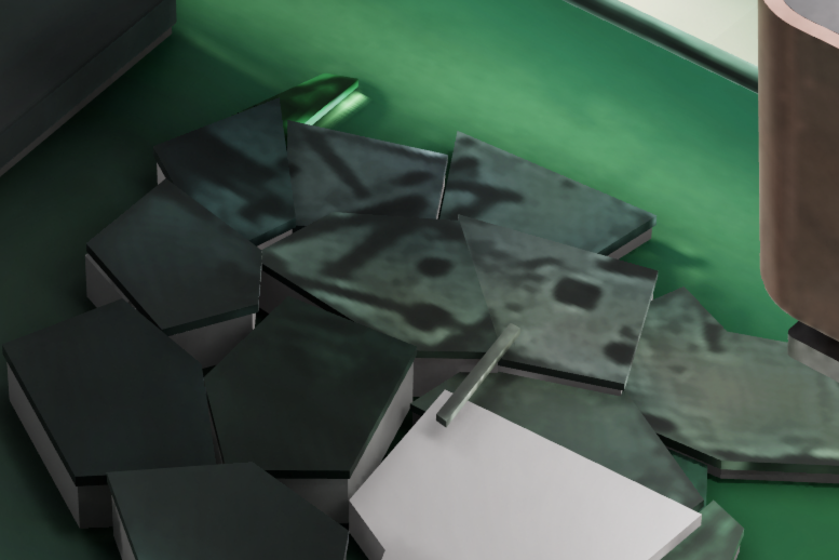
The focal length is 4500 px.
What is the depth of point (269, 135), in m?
1.252
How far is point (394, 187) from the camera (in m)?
1.241
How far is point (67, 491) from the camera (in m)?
1.160
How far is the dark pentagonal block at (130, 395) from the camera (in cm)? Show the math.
Physical span ≈ 4.6 cm
Edge pixels: (44, 429), (201, 368)
Apparent span = sqrt((201 - 44)^2 + (429 - 368)^2) = 168 px
Depth = focal length * physical span / apparent span = 4500 * 4.6 / 168 = 123.2 cm
